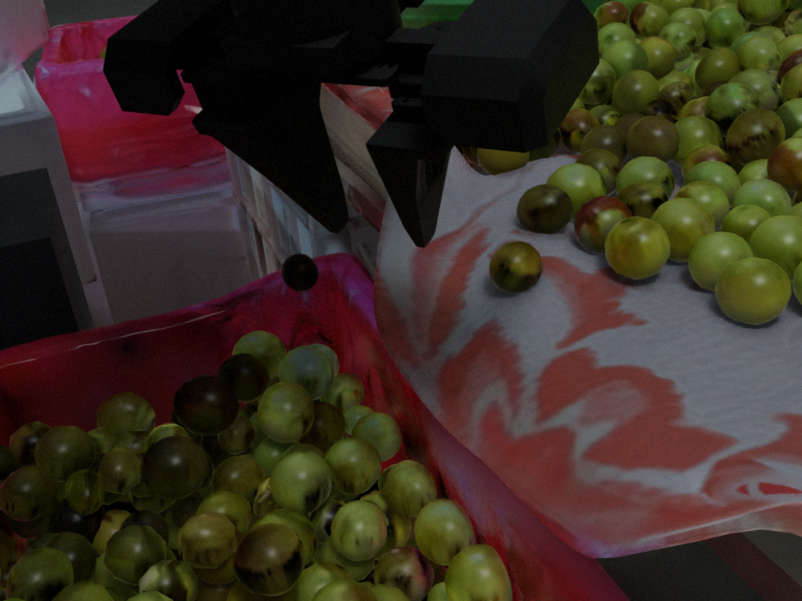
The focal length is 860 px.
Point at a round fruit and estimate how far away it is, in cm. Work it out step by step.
Position in the image: (518, 270)
Opposite edges: (490, 276), (541, 258)
Apparent size = sqrt((541 - 490)^2 + (276 - 258)^2) = 54 px
Physical size ≈ 2.7 cm
Depth = focal length * physical size / apparent size = 860 * 2.7 / 54 = 43.0 cm
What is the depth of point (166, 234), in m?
1.029
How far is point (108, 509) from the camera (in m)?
0.532
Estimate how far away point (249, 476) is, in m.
0.461
